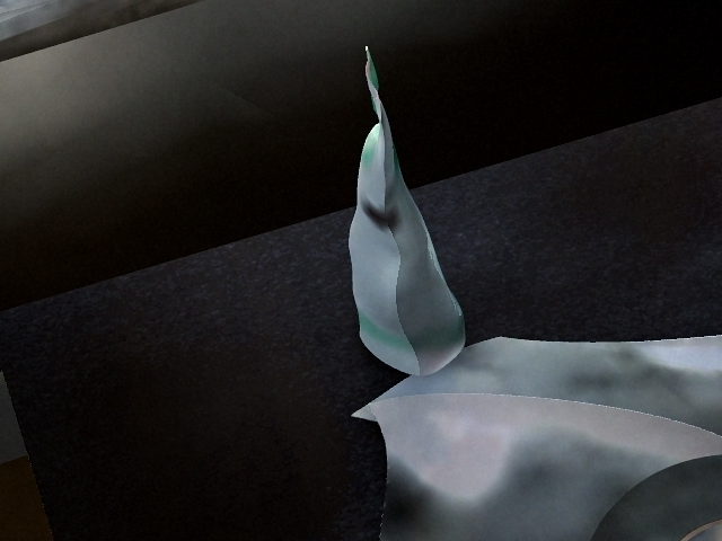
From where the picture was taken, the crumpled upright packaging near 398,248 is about 4 feet away.
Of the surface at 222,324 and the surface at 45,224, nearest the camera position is the surface at 222,324.
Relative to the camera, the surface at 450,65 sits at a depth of 7 feet.
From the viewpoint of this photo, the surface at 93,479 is 4 feet away.
